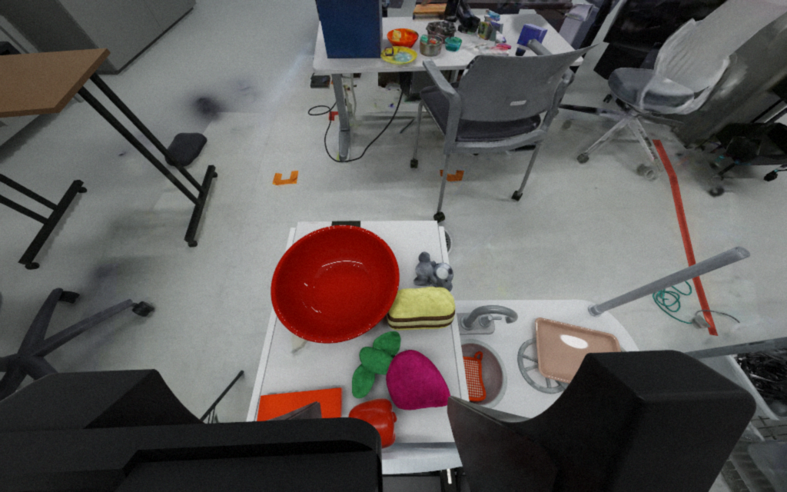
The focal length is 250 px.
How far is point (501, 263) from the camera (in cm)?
130.5
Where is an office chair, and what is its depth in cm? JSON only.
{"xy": [642, 96], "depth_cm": 125.9}
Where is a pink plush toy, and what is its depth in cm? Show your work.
Position in the image: (410, 367)
Opposite edges: (360, 360), (444, 381)
Apparent size = √((444 - 360)² + (381 - 360)²) = 87 px
Real size ≈ 10.0 cm
Distance = focal length · real size / apparent size = 250 · 10.0 / 87 = 28.7 cm
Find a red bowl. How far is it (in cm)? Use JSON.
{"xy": [347, 287], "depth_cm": 36.3}
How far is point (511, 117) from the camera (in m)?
1.039
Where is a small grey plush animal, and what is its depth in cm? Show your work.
Position in the image: (439, 272)
Opposite edges: (415, 267), (453, 274)
Apparent size = √((453 - 415)² + (274 - 267)²) = 39 px
Real size ≈ 5.3 cm
Distance = focal length · real size / apparent size = 250 · 5.3 / 39 = 34.0 cm
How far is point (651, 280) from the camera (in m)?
1.256
